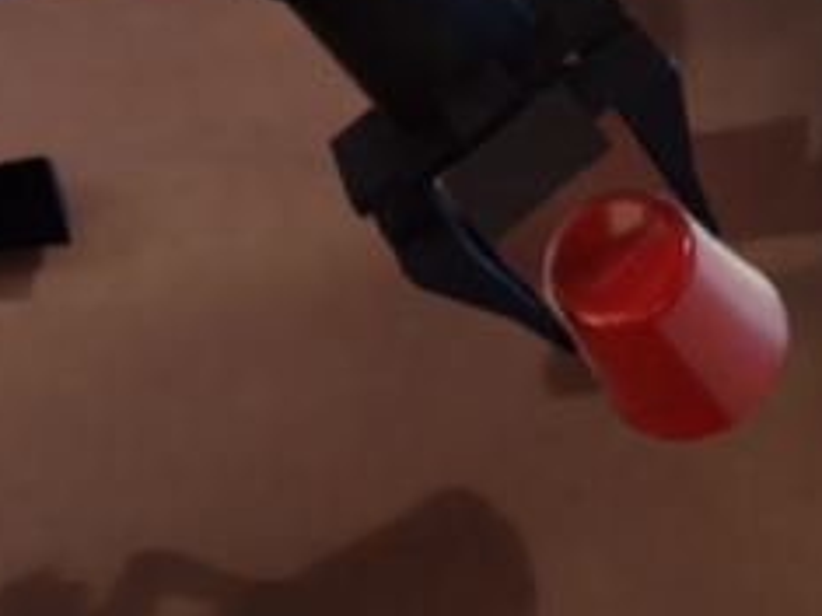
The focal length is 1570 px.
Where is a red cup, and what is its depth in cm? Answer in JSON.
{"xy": [662, 334], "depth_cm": 52.5}
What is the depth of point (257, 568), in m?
0.643
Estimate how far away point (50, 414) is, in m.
0.687
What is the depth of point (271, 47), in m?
0.820
